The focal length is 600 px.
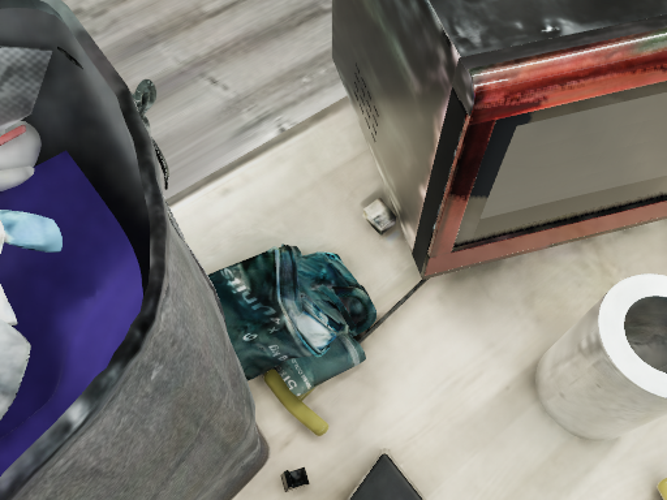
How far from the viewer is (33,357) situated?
1.381ft

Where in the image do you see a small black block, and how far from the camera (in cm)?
(301, 475), 54.1 cm

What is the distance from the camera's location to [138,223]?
543mm

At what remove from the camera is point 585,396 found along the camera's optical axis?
0.497 metres

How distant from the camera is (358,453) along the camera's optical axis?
1.815ft

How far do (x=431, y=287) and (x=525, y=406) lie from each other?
15.0 cm

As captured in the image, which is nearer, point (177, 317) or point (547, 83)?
point (177, 317)

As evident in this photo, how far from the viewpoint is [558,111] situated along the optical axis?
431mm

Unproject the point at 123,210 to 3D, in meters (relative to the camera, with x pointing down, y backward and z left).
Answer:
(-0.037, -0.555, 0.195)

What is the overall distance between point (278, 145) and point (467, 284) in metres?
0.278

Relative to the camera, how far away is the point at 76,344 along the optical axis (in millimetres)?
374

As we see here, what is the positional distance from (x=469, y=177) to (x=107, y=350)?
11.35 inches

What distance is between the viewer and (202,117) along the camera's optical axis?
185.4 centimetres

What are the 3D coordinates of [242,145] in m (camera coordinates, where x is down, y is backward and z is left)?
(-0.316, -1.805, 0.273)

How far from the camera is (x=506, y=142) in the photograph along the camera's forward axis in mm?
446

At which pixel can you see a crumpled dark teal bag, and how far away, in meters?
(282, 332), 0.538 meters

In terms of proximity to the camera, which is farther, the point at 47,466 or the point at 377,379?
the point at 377,379

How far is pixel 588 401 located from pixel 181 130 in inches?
61.91

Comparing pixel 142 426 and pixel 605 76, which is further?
pixel 605 76
